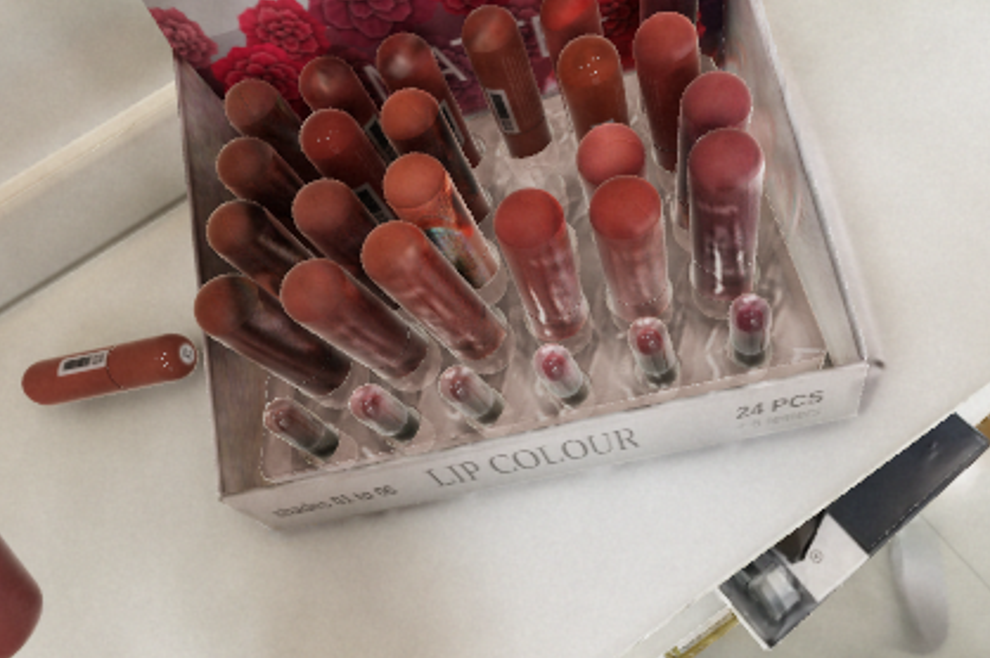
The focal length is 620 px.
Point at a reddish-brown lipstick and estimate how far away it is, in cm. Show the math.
Position in the image: (451, 323)
Endpoints: (409, 314), (454, 269)
Size in pixels = √((454 − 409)² + (314 − 269)²) = 64 px
Physical size ≈ 2.1 cm
Distance = focal length × physical size ÷ size in pixels = 620 × 2.1 ÷ 64 = 20.3 cm
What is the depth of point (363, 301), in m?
0.20
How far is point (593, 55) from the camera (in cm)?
20.2
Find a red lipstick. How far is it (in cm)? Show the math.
Position in the image: (645, 280)
Endpoints: (597, 251), (665, 244)
Size in pixels = √((665 − 597)² + (251 − 244)²) = 68 px
Physical size ≈ 2.0 cm
Distance = focal length × physical size ÷ size in pixels = 620 × 2.0 ÷ 68 = 18.2 cm
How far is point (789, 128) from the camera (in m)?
0.20
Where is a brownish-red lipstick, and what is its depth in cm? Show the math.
Position in the image: (354, 306)
Endpoints: (336, 345), (371, 292)
Size in pixels = √((371 − 336)² + (345 − 292)²) = 64 px
Physical size ≈ 2.1 cm
Distance = focal length × physical size ÷ size in pixels = 620 × 2.1 ÷ 64 = 20.3 cm
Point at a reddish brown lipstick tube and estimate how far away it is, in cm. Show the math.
Position in the image: (183, 356)
Endpoints: (21, 387), (196, 352)
Size in pixels = √((196 − 21)² + (387 − 352)²) = 178 px
Physical size ≈ 7.7 cm
Distance = focal length × physical size ÷ size in pixels = 620 × 7.7 ÷ 178 = 26.8 cm
